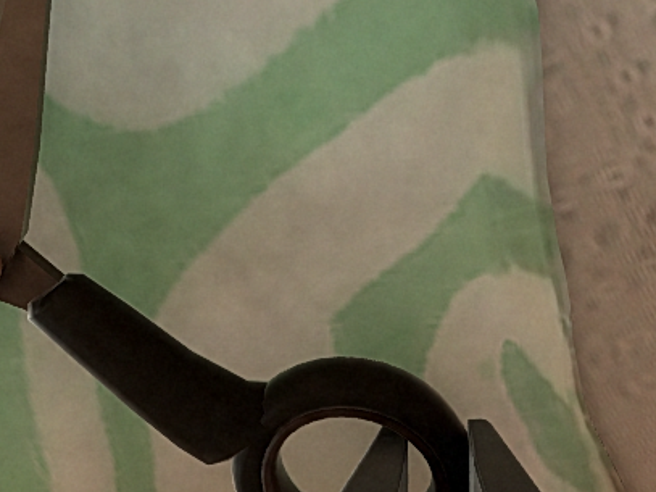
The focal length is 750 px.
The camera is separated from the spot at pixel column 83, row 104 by 0.13 metres.
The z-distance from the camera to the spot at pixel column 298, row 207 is 0.14 metres.
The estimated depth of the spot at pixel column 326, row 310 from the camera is 0.15 metres.
